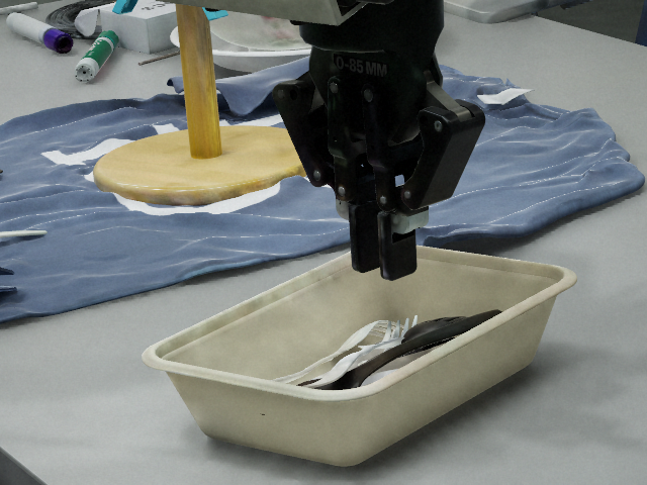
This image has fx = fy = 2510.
<question>Which is farther out, the wooden mug tree located at (202, 166) or the white plastic utensil located at (343, 364)? Tell me briefly.</question>
<answer>It would be the wooden mug tree.</answer>
<question>Say which is nearer to the lens: the point at (304, 403) or the point at (219, 31). Tell me briefly.</question>
<answer>The point at (304, 403) is the nearer one.</answer>
<question>Between the wooden mug tree located at (202, 166) and the point at (588, 108), how far is it? Report lengths in meters. Tell me briefly.</question>
<answer>My estimate is 0.29 meters.</answer>
<question>Does the green marker located at (84, 68) fall at a range of less than 0.9 meters from the camera?</question>
<answer>no</answer>
